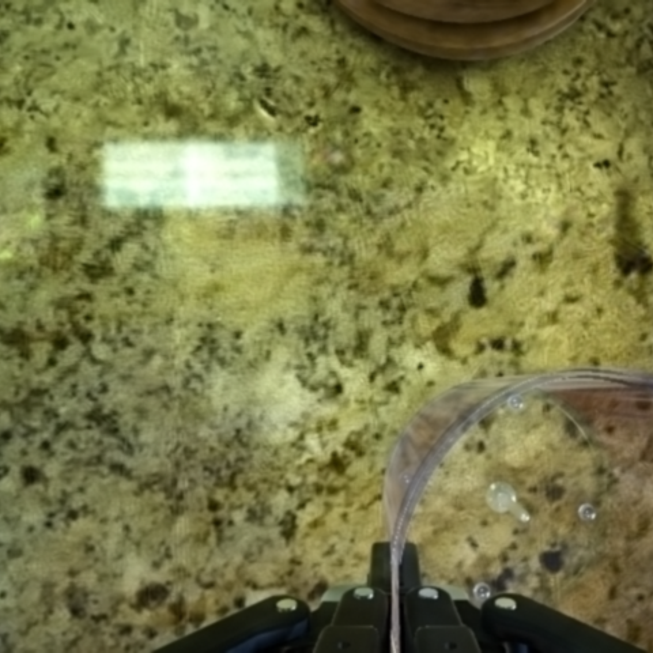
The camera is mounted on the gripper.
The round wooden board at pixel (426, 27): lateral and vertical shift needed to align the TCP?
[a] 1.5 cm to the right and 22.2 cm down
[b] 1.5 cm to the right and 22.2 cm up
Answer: b
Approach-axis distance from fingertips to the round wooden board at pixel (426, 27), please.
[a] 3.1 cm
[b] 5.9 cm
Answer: b
